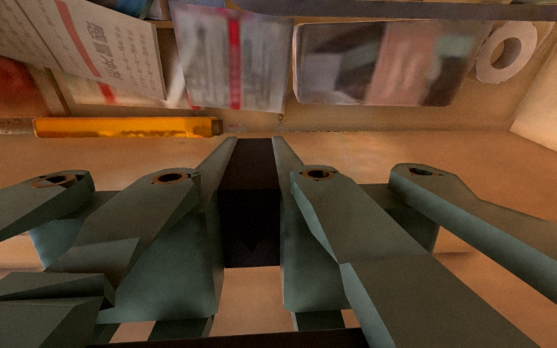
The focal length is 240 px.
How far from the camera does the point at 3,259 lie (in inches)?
4.36

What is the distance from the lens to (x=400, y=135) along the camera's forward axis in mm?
202

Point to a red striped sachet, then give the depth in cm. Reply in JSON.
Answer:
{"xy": [216, 73], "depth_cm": 16.9}

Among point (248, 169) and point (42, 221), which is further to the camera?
point (248, 169)

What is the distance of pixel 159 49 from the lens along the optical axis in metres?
0.164

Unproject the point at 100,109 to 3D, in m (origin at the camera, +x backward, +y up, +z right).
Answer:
(-0.185, 0.050, -0.137)

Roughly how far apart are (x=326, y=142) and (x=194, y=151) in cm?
9.8

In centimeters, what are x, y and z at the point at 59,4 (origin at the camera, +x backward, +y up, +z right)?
(-12.0, 8.4, -10.9)

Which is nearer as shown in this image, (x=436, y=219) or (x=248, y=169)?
(x=436, y=219)

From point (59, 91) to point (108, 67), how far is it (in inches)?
2.23

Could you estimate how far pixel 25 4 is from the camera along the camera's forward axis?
12.2 centimetres

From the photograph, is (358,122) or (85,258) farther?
(358,122)

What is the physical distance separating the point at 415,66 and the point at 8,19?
0.237 meters

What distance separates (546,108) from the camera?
0.609 feet

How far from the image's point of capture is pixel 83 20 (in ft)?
0.411

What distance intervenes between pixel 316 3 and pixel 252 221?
84 mm

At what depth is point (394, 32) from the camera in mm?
144

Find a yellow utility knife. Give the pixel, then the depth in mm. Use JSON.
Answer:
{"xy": [192, 129], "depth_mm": 172}

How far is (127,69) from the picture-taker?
15.3 centimetres

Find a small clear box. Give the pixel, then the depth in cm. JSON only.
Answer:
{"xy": [347, 75], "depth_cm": 15.6}
